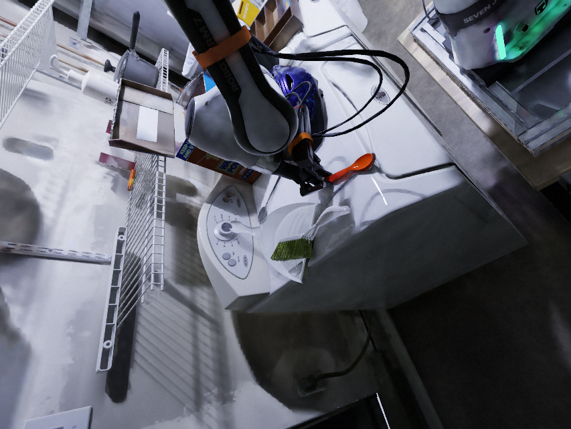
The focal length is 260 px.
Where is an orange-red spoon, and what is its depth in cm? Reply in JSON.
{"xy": [365, 158], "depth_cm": 61.0}
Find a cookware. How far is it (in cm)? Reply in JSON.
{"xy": [120, 66], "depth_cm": 102.2}
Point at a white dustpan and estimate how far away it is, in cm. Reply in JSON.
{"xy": [274, 225], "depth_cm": 78.9}
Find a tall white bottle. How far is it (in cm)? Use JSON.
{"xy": [96, 88], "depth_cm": 84.3}
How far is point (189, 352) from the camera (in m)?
0.83
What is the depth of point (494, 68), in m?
0.52
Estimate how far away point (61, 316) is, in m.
0.68
